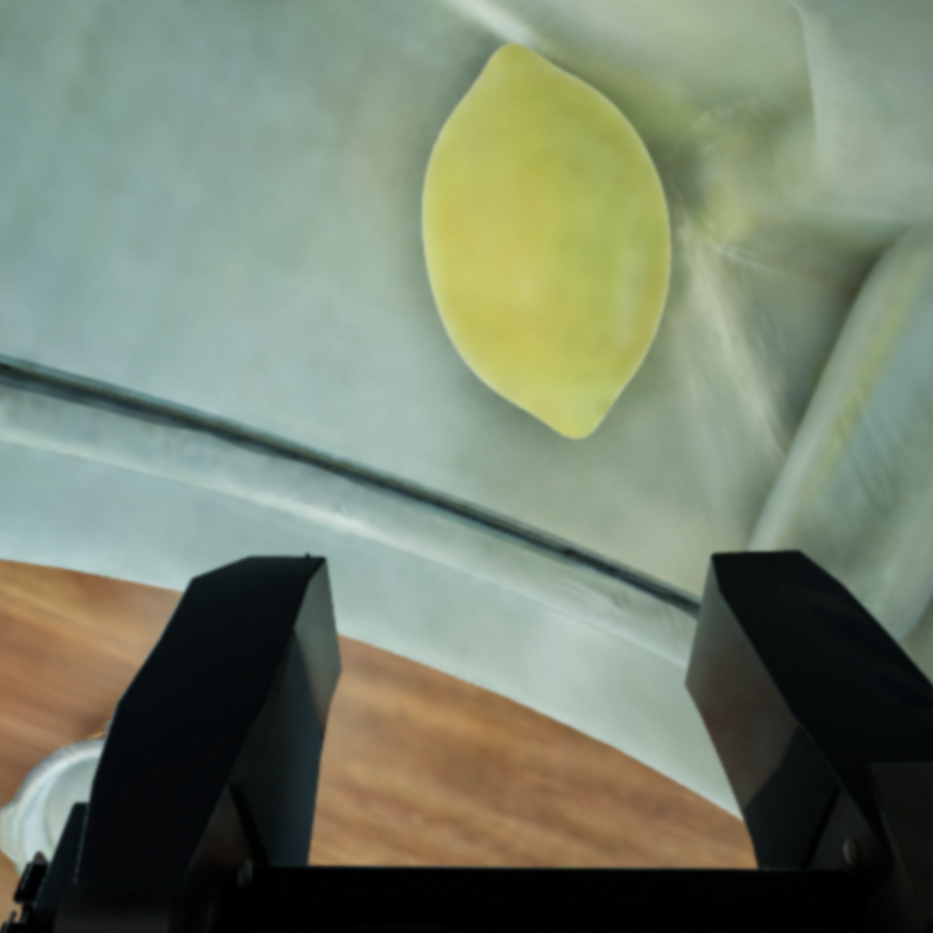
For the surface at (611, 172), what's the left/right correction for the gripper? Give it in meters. 0.015 m right
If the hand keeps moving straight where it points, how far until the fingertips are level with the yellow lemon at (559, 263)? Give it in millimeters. 39 mm
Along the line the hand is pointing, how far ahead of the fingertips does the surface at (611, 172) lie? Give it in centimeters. 4.9 cm
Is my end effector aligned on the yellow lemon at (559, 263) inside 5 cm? yes
